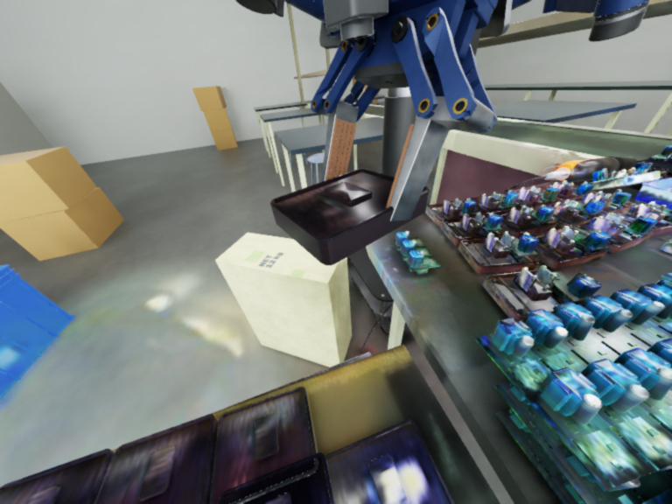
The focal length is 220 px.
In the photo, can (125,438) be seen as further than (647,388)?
Yes

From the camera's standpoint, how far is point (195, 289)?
4.847 feet

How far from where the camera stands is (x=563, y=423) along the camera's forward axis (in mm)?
138

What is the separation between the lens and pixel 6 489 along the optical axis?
0.203 m

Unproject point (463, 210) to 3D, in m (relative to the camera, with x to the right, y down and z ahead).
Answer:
(0.282, -0.092, 0.484)

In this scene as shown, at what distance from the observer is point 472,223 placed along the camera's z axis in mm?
431

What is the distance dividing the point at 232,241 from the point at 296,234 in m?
1.970

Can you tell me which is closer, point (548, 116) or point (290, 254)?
point (290, 254)

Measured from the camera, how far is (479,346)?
0.267 m

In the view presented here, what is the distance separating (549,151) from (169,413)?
184.5 centimetres

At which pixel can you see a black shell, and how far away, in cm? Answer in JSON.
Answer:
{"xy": [359, 220], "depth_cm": 13.3}

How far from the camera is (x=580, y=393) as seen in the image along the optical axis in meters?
0.132

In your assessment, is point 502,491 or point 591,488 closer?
point 591,488

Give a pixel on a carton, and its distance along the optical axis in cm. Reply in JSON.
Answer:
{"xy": [318, 323], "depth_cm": 79.4}

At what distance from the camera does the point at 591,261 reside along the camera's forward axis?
0.360 m

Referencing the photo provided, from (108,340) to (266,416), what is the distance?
157.0 cm

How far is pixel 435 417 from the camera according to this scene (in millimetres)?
234

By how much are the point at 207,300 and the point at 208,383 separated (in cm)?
54.5

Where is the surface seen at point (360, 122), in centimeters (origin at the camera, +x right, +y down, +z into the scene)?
(18.5, -99.3, 168.4)
